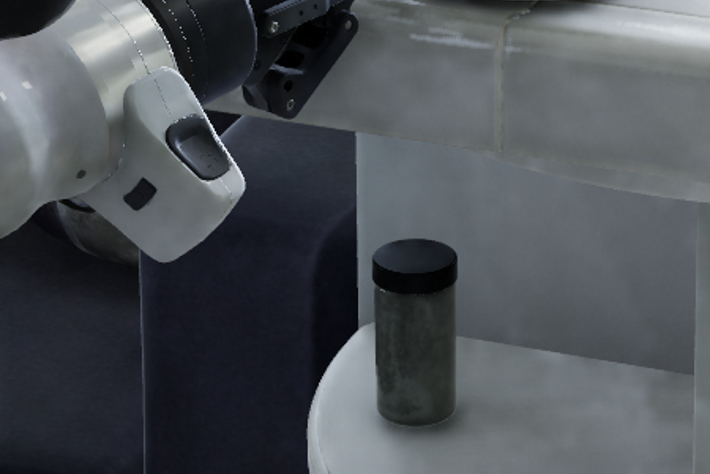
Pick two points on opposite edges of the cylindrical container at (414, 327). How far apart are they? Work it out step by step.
Physical size ~ 4.2 cm
Edges: (375, 354), (455, 353)
Apparent size = sqrt((455 - 375)**2 + (354 - 353)**2) = 80 px
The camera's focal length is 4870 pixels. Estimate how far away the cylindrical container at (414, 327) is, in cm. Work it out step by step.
Depth = focal length * physical size / apparent size = 4870 * 4.2 / 80 = 255.7 cm
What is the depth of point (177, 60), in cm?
212.0
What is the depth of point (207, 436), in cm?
290.4
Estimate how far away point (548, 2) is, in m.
2.298
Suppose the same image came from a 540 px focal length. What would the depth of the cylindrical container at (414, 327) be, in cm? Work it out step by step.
Depth = focal length * physical size / apparent size = 540 * 4.2 / 80 = 28.4 cm
